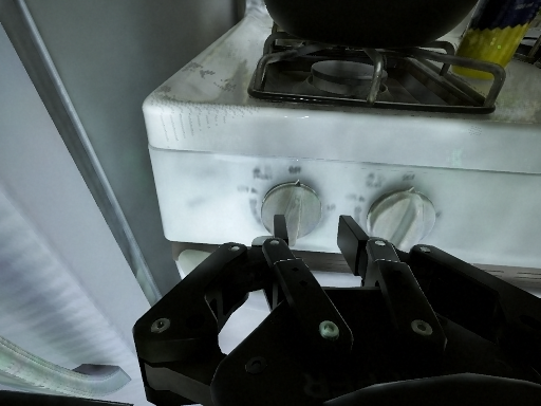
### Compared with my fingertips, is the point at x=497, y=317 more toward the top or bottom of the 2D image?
Bottom.

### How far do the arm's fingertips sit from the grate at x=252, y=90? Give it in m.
About 0.137 meters.

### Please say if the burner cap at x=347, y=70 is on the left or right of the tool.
Right.

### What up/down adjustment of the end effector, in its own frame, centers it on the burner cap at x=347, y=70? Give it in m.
Up 0.118 meters.

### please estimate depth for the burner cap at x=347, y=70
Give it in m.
About 0.289 meters.

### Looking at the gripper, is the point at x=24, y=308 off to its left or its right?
Left.

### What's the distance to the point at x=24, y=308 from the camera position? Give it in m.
About 0.204 meters.

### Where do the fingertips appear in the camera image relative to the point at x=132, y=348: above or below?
Above.

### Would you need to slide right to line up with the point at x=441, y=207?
Yes.

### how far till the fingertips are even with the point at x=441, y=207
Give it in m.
About 0.042 meters.

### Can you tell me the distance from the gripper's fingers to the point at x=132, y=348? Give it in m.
About 0.230 meters.

